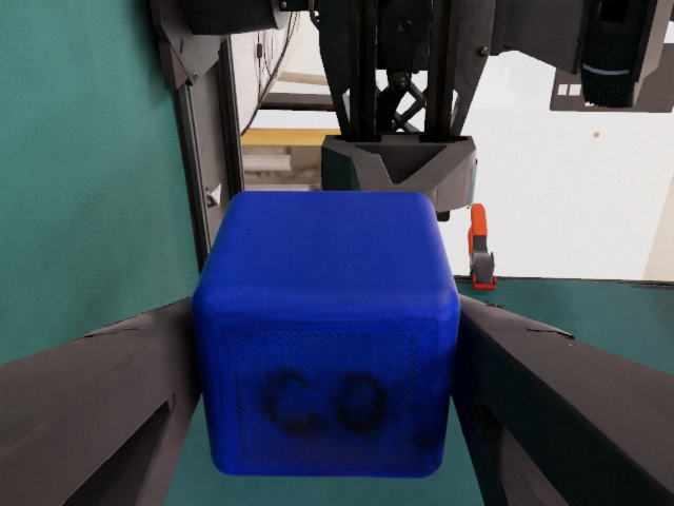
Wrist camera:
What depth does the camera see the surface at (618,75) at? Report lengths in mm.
282 mm.
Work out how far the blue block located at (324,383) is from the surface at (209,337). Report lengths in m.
0.019 m.
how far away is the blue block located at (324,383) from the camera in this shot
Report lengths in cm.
9.7 cm.
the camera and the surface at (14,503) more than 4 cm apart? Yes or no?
Yes.
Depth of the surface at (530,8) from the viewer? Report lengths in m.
0.278 m.
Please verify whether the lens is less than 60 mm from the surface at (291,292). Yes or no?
No.
